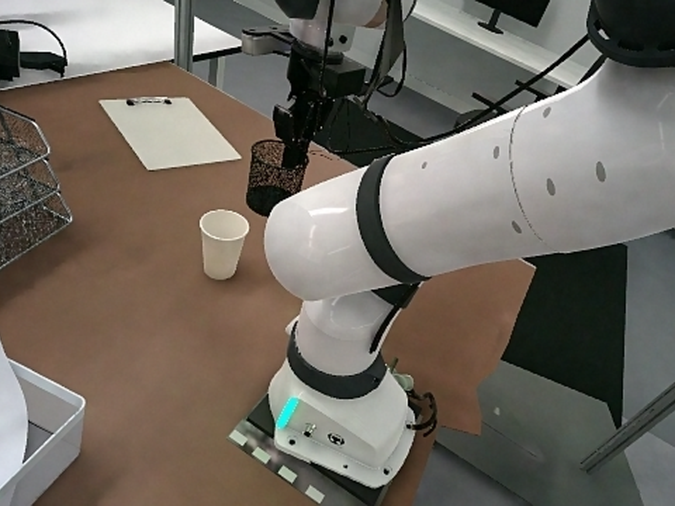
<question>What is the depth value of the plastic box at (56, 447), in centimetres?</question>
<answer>51.0 centimetres</answer>
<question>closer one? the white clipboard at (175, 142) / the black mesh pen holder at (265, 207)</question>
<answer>the black mesh pen holder</answer>
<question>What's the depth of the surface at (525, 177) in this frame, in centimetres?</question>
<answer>28.1 centimetres</answer>
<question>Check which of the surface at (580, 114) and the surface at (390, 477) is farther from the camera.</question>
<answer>the surface at (390, 477)</answer>
